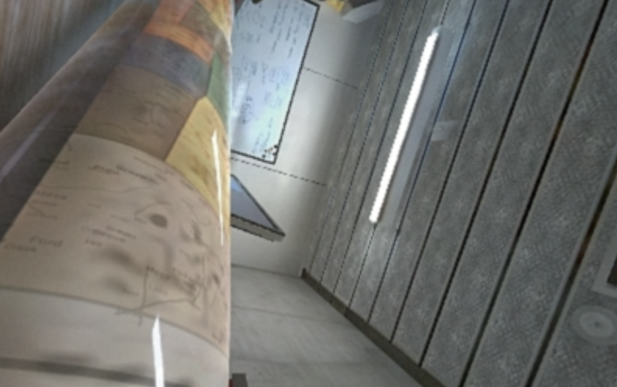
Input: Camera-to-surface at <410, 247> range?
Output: 196.0 centimeters
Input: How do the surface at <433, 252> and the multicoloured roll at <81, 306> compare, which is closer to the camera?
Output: The multicoloured roll at <81, 306>
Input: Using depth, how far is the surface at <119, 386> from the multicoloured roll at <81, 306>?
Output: 1.7 centimeters
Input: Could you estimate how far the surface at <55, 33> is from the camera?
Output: 14.2 centimeters
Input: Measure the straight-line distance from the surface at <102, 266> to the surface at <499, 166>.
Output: 186.2 centimeters
